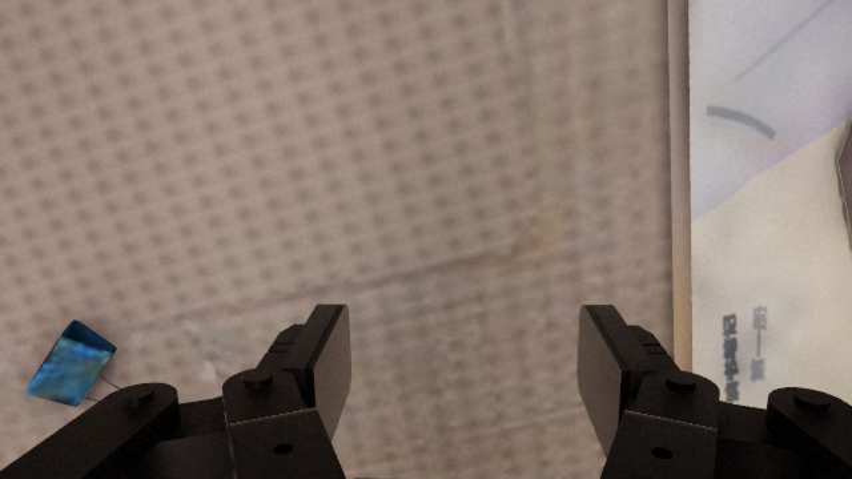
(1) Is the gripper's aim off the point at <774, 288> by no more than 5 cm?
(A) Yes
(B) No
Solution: B
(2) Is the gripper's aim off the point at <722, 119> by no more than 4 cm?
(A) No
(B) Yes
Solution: A
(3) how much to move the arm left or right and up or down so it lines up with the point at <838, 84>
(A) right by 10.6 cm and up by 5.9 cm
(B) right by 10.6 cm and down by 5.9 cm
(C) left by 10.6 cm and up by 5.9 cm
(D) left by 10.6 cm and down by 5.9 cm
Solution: A
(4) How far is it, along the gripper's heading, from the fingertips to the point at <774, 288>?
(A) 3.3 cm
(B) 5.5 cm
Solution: B
